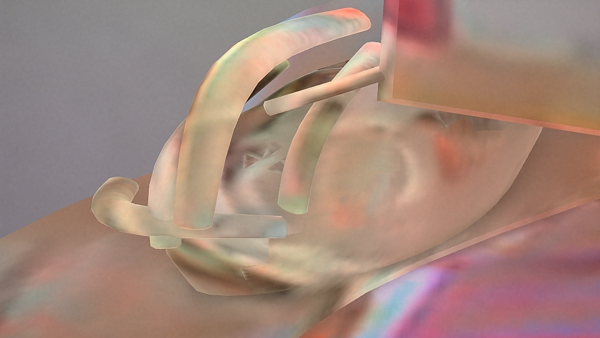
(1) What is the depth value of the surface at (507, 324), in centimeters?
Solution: ~61.3 centimetres
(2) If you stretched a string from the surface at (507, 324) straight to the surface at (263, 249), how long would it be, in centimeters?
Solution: ~6.7 centimetres
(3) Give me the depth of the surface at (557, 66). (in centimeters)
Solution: ~56.3 centimetres
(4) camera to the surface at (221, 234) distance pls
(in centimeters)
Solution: ~57.4 centimetres
